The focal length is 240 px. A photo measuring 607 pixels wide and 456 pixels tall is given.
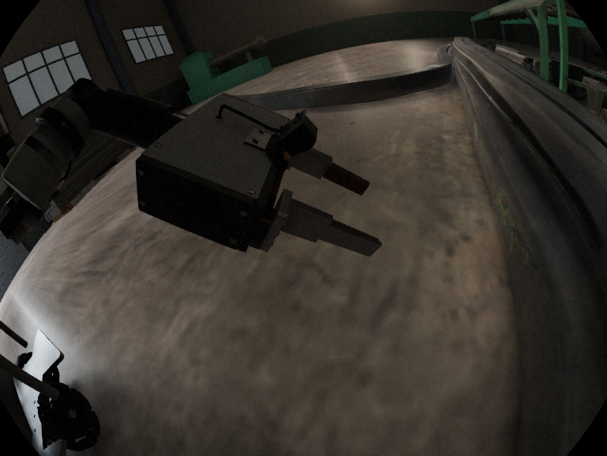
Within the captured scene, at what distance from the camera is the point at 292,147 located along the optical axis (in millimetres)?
164

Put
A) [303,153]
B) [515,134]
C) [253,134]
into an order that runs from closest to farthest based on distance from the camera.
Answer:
[253,134]
[303,153]
[515,134]

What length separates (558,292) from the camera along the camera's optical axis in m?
0.140

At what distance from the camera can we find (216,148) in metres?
0.145

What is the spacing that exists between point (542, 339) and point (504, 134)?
44.7cm

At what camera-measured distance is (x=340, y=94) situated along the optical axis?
3.344 ft

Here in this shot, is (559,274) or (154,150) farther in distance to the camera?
(559,274)

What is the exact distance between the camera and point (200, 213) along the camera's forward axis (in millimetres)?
134

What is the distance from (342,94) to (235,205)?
1.106 m

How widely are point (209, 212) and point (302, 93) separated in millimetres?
1218

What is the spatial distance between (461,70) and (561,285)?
118.6cm

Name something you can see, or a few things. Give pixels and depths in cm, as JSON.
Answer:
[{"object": "dark grey curved strip", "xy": [401, 87], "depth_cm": 92.4}]

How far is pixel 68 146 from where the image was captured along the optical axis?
12.5cm

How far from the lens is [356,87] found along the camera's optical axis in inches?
37.63

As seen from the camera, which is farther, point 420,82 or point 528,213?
point 420,82

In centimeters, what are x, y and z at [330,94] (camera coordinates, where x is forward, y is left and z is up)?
(104.4, -13.3, 65.1)

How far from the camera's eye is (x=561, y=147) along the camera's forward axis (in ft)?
0.613

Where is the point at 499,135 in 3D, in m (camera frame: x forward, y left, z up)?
(0.376, -0.430, 0.203)
